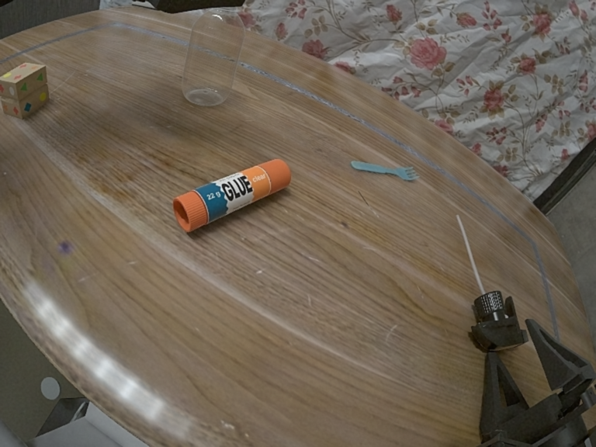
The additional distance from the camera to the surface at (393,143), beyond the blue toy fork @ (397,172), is 6 centimetres.
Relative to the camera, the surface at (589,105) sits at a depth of 39 centimetres.
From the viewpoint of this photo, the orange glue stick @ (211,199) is 19 centimetres away.
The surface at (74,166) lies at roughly 19 centimetres from the camera.
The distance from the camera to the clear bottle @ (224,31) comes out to 24 centimetres.
